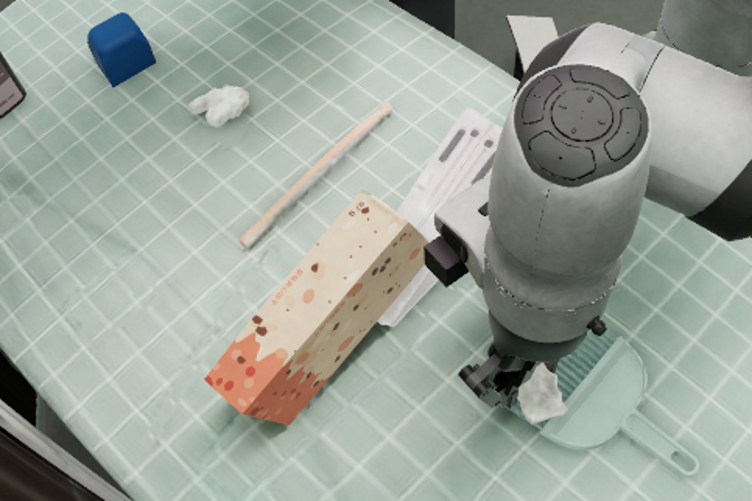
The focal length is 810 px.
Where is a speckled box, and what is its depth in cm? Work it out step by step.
Location: (327, 290)
Endpoints: (238, 410), (401, 216)
Apparent span = sqrt((401 - 238)^2 + (410 - 216)^2) = 253 px
Physical span ≈ 20.5 cm
Distance from the camera = focal length * physical span / apparent span = 810 * 20.5 / 253 = 65.6 cm
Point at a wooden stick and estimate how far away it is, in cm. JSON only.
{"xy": [323, 168], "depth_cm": 83.0}
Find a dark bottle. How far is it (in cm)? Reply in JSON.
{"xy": [2, 84], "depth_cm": 84.9}
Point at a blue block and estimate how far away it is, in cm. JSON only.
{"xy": [114, 49], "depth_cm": 86.4}
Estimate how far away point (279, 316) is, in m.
0.645
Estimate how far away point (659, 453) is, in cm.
69.8
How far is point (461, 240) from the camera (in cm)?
53.3
